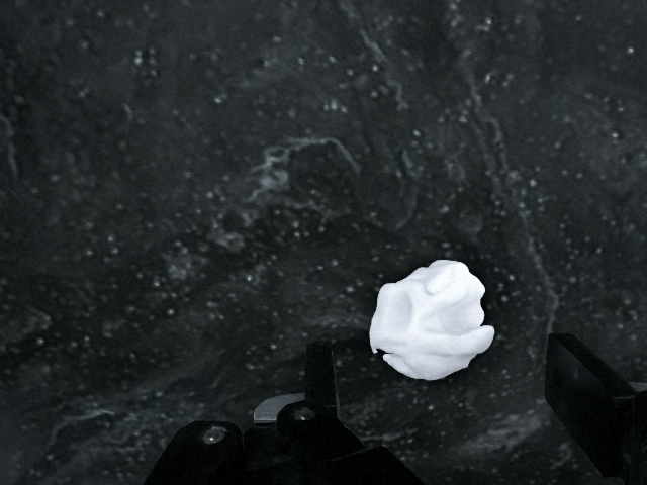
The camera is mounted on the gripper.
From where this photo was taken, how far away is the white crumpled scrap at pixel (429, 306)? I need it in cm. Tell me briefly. I'd estimate 16.7 cm.
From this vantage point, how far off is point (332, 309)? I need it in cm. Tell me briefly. Approximately 18.5 cm.
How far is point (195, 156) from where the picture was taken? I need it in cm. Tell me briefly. About 16.7 cm from the camera.
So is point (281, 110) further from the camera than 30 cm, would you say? No.
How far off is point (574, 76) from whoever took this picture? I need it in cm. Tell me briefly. Around 16.2 cm.
